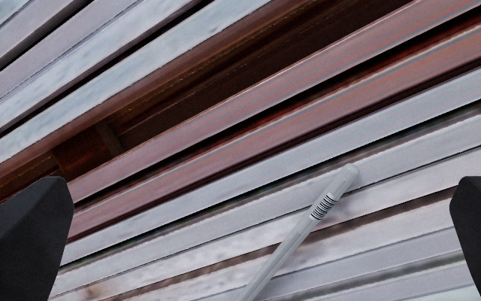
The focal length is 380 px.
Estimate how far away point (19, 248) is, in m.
0.067
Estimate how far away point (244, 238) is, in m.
0.241
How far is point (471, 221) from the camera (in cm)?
7.9
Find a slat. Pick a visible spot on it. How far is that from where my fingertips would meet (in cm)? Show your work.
Where the fingertips would meet: pixel (262, 194), depth: about 8.6 cm
Slat: pixel (297, 113), depth: about 20.6 cm
Ahead = object depth - fingertip depth = 20.6 - 8.6 = 12.0 cm
Right of the fingertips: about 2.6 cm
Down from the fingertips: about -3.0 cm
Total distance = sqrt(ahead^2 + right^2 + down^2) = sqrt(12.0^2 + 2.6^2 + (-3.0)^2) = 12.6 cm
